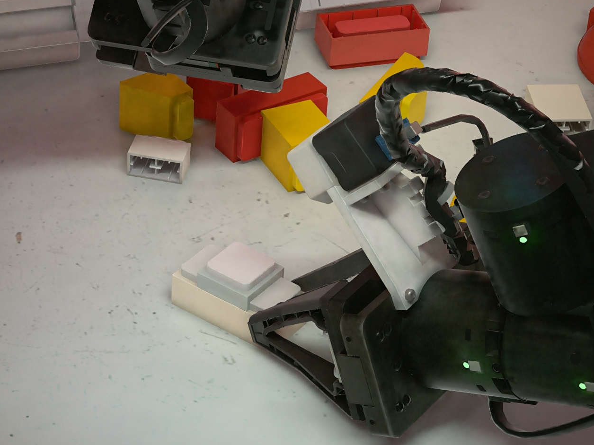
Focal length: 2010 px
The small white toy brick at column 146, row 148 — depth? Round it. 44 inches.
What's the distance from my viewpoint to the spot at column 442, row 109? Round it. 47 inches.
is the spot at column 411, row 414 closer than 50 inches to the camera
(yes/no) Yes.
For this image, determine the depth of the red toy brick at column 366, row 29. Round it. 49 inches.
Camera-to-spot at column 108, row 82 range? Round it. 48 inches.
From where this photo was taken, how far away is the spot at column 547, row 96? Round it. 47 inches.
